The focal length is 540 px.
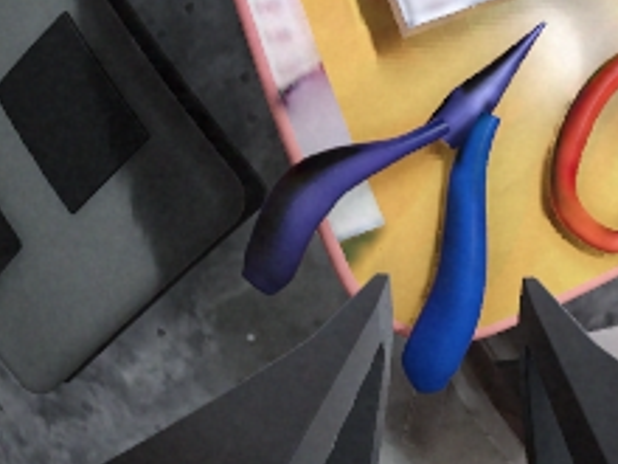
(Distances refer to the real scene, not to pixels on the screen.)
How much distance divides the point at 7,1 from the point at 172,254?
0.40 meters

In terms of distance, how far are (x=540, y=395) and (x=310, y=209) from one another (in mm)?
83

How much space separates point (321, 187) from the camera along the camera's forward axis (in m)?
0.15

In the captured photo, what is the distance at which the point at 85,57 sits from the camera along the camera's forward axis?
1.965 feet

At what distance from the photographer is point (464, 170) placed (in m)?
0.15

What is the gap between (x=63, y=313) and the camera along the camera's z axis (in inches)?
26.53

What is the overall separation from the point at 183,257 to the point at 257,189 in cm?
13.4

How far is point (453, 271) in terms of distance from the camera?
154mm

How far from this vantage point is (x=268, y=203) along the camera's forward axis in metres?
0.16

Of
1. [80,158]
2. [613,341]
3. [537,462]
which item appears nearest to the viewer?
[537,462]

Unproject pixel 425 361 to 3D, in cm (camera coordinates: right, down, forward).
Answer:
(3.3, 4.0, 15.8)

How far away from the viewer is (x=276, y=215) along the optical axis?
0.511ft

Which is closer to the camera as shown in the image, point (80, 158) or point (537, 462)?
point (537, 462)

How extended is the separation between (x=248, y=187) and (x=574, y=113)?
58.2 centimetres

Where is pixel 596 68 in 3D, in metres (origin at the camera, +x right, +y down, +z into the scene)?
(0.089, -0.049, 0.144)

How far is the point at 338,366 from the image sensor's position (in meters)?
0.07

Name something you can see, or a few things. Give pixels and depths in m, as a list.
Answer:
- pliers [316, 187]: 0.152 m
